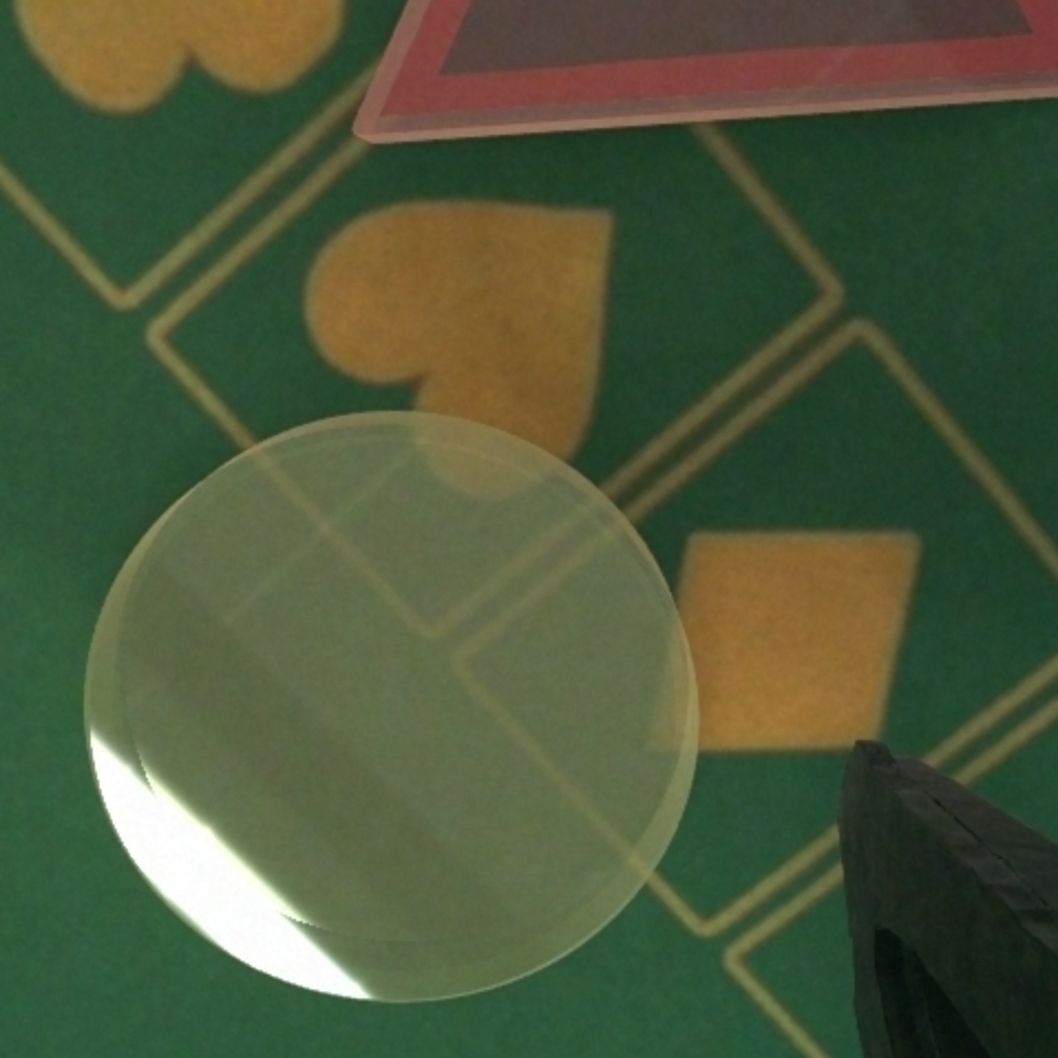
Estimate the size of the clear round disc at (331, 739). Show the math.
Physical size ~ 6.0 cm
Opposite edges: (121, 845), (662, 574)
Size in the image = sqrt((662 - 121)**2 + (845 - 574)**2) = 605 px
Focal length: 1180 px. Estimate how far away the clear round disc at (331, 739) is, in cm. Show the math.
Distance from the camera = focal length * physical size / size in the image = 1180 * 6.0 / 605 = 11.7 cm
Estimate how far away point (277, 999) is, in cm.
13.1
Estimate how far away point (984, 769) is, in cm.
12.6
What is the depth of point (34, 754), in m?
0.126
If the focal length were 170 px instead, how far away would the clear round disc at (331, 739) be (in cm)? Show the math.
Distance from the camera = focal length * physical size / size in the image = 170 * 6.0 / 605 = 1.7 cm
